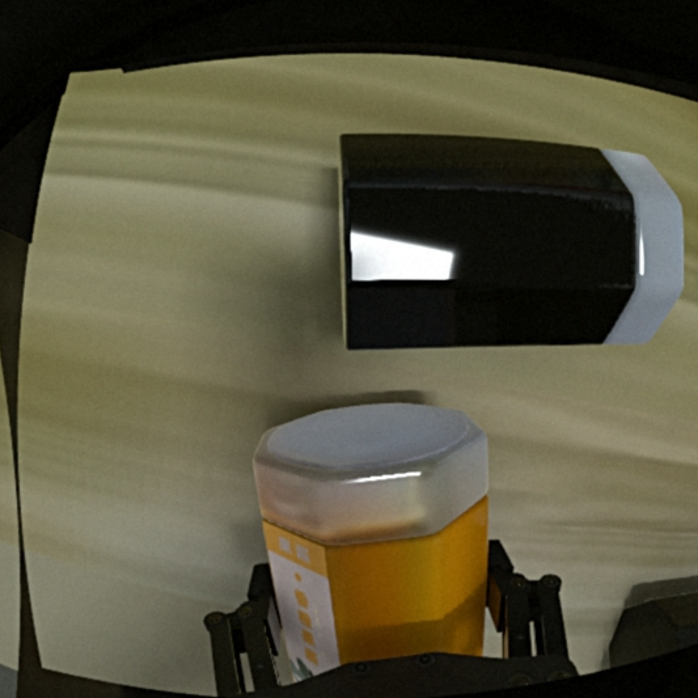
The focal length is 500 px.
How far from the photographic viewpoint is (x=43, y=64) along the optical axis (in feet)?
0.043

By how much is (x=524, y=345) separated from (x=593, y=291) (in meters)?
0.031

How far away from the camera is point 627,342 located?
16.0 cm

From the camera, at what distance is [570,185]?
0.442 ft

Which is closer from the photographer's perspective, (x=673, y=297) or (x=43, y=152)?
(x=43, y=152)

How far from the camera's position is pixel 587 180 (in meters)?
0.137

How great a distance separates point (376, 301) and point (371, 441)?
0.131ft

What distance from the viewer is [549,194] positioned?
134mm

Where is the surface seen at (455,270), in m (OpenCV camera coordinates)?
(0.029, -0.022, 0.136)

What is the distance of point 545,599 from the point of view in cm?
12.9

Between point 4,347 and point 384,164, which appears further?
point 384,164

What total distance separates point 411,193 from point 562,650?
131 mm

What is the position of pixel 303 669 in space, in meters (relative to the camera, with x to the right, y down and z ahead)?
(-0.015, 0.108, 0.145)

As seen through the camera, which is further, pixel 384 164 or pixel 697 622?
pixel 697 622

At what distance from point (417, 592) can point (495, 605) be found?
34 mm

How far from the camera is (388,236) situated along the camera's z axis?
13.4 cm

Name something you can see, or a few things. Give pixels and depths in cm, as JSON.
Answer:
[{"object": "dark jam jar", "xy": [410, 219], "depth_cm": 13.4}]

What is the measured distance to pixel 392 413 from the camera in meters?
0.171
